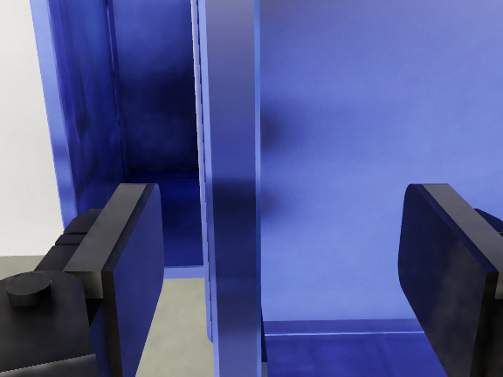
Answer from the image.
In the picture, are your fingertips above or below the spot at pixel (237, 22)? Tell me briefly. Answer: In the picture, the fingertips are below the spot at pixel (237, 22).
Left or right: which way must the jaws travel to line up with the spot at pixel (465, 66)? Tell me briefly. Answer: Right.
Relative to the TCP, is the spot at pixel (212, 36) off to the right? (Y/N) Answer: N
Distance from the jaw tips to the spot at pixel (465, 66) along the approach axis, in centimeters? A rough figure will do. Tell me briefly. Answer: I'd say 18cm.
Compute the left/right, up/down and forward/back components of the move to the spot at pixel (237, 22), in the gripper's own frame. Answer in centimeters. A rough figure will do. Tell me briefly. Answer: Move 1cm left, 4cm up and 1cm forward.
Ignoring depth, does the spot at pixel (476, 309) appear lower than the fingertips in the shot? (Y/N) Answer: Y.
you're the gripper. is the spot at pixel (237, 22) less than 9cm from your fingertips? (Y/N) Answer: Y
